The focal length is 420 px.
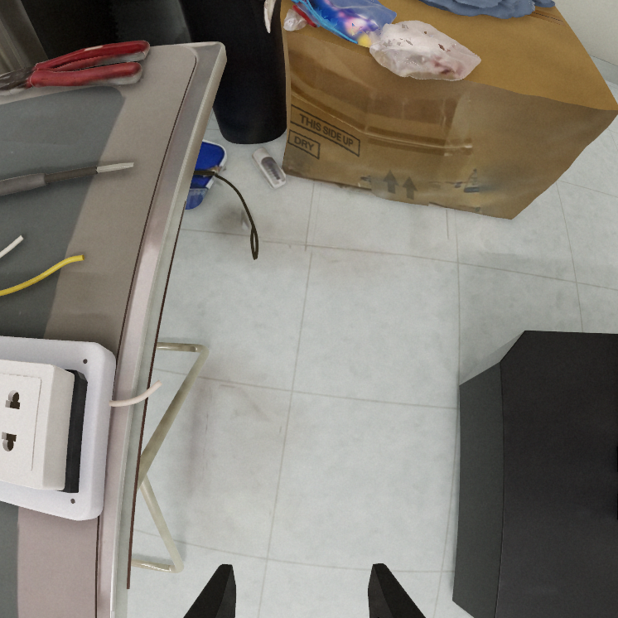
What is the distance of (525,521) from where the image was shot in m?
0.580

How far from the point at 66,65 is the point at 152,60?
87mm

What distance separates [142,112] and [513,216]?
1.055 metres

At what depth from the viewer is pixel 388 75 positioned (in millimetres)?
622

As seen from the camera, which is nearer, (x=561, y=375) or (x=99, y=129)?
(x=99, y=129)

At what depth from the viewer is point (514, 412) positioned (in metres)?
0.651

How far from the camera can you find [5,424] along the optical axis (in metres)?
0.152

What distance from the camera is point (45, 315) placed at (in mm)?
222

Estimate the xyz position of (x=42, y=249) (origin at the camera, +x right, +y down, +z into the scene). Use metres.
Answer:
(-0.178, -0.039, 0.239)

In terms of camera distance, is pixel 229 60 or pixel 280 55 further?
pixel 280 55

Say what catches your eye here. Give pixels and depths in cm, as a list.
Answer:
- red handled pliers (52, 71): 29.5 cm
- slim blue tipped screwdriver (27, 183): 24.8 cm
- pale plastic bag (423, 50): 53.2 cm

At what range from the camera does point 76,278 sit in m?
0.231

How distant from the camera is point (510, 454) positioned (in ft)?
2.048

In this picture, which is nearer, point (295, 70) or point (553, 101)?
point (553, 101)

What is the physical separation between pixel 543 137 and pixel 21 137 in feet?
2.804

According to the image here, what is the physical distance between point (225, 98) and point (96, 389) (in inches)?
39.20

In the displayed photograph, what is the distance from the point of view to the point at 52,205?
252 millimetres

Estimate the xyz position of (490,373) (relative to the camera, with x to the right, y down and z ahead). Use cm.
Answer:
(33.7, 12.0, 71.9)
